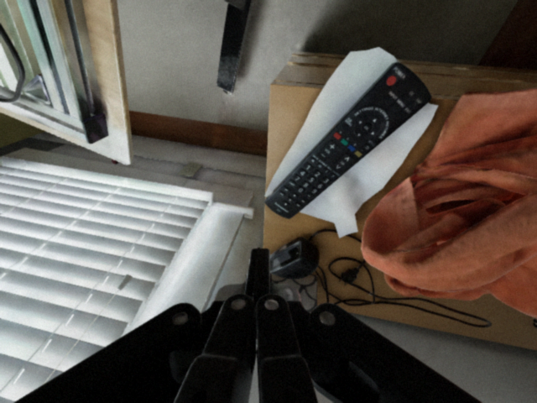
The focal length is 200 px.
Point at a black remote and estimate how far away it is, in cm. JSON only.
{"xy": [398, 102], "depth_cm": 18.4}
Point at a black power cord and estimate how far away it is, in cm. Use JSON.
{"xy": [353, 273], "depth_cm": 37.6}
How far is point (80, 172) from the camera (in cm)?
76.3
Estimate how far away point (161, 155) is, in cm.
102.9
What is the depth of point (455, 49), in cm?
72.0
